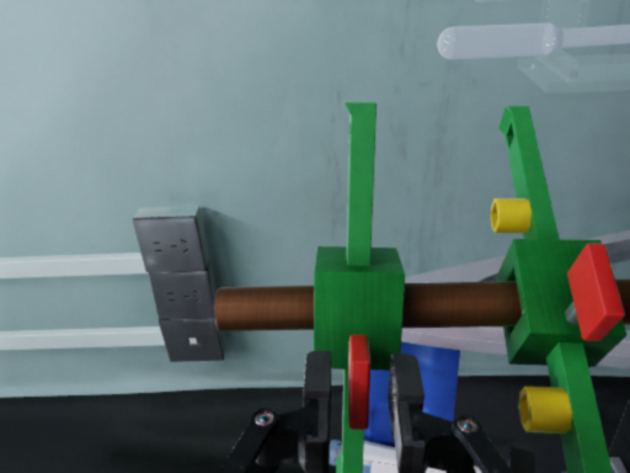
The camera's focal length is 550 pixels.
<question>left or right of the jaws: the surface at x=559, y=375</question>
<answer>right</answer>
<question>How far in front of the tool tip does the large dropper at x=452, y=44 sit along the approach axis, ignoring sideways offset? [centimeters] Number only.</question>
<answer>12.2</answer>
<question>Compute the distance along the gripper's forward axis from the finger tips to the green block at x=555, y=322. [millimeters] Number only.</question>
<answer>12</answer>
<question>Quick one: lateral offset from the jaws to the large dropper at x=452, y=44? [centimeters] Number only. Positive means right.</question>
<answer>4.1</answer>
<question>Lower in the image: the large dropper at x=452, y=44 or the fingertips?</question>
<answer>the fingertips</answer>
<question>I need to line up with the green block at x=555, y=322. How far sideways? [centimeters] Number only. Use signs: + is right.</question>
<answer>6.2</answer>
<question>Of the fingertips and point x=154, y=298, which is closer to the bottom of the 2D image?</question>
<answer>the fingertips</answer>
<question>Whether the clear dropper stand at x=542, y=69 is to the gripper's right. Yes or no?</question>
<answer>yes</answer>
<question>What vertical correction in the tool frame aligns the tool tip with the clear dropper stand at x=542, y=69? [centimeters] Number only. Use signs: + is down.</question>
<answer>-7.2</answer>
